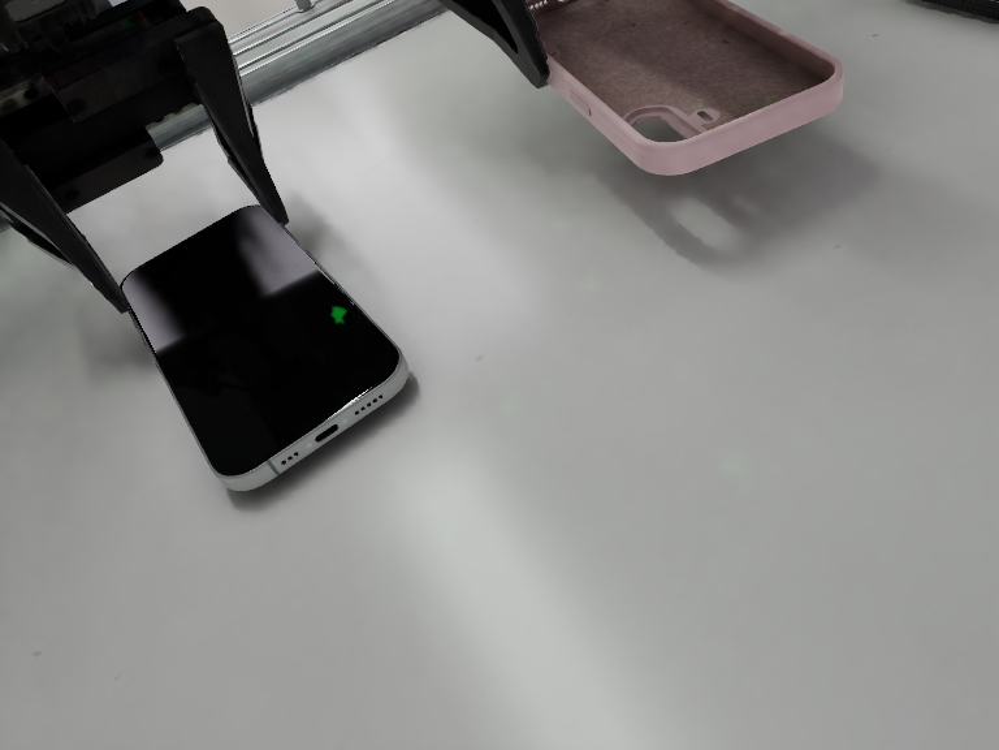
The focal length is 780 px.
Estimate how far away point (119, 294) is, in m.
0.308
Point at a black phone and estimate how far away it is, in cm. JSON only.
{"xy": [308, 361], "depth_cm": 27.0}
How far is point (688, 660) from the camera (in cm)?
17.5
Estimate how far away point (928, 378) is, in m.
0.209
